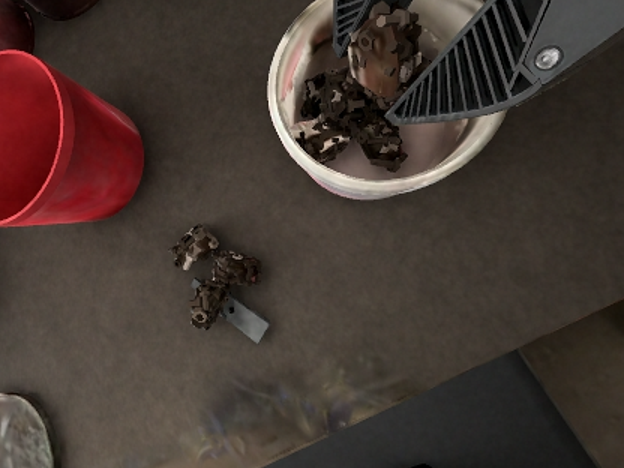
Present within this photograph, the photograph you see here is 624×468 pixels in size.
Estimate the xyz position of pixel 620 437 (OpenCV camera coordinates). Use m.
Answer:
(0.586, 0.392, 0.830)

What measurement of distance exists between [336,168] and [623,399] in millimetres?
924

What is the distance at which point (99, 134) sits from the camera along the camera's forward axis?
0.18 meters

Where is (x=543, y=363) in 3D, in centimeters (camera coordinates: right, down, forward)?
(46.9, 26.4, 84.2)

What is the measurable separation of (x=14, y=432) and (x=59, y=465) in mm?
51

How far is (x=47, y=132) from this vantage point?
0.748 ft

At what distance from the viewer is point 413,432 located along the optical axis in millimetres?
606

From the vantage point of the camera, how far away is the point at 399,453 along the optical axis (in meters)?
0.61

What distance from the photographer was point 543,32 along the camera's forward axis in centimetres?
8.0

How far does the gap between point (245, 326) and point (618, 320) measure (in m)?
0.89

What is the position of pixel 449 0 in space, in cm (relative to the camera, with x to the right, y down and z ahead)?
(5.9, -10.9, 15.5)

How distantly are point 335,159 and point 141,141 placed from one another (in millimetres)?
156

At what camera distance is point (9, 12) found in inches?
8.93

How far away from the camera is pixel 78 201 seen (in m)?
0.18

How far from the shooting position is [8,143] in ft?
0.67

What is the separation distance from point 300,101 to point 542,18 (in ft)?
0.48

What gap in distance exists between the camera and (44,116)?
0.22 metres

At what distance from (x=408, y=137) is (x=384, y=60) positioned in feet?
0.33
